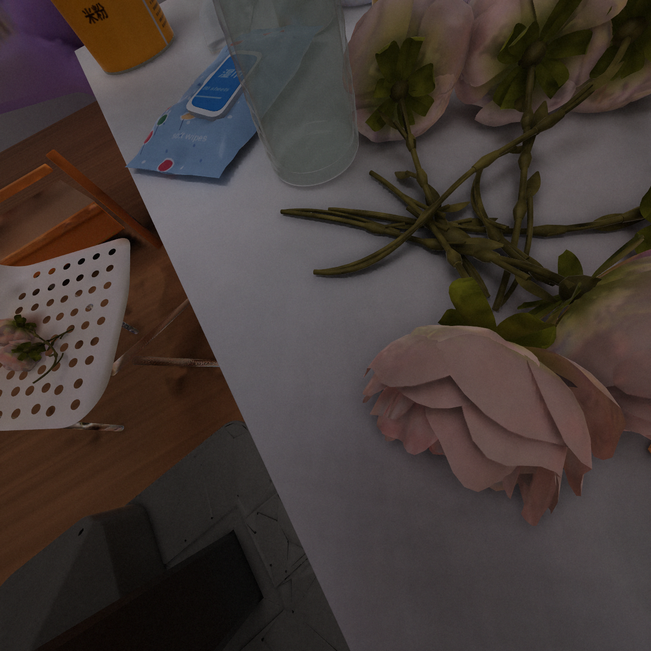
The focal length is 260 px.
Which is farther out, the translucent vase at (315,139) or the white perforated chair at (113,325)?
The white perforated chair

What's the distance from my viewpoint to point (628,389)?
About 70 mm

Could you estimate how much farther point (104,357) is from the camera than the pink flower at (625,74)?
About 397 mm

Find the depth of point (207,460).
About 582 mm

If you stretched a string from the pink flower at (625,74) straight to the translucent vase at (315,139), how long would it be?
About 187 mm

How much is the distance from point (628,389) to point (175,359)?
About 741 mm

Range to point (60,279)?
About 672 mm

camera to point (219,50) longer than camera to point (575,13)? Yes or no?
Yes

